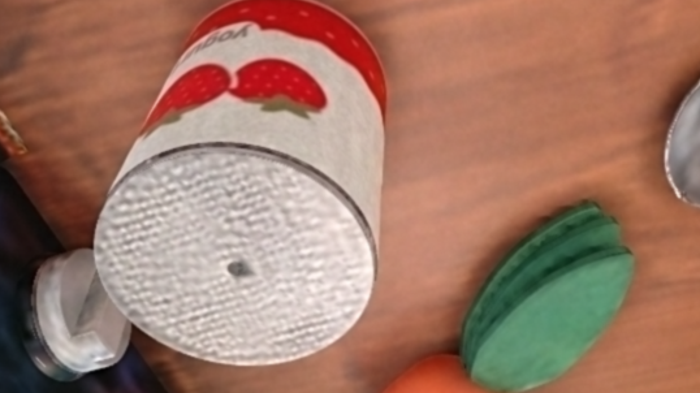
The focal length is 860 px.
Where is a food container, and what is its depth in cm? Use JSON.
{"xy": [203, 216], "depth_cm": 13.3}
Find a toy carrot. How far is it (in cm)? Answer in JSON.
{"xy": [551, 290], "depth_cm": 20.0}
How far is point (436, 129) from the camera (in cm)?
19.5
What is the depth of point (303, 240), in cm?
13.6
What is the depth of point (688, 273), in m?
0.221
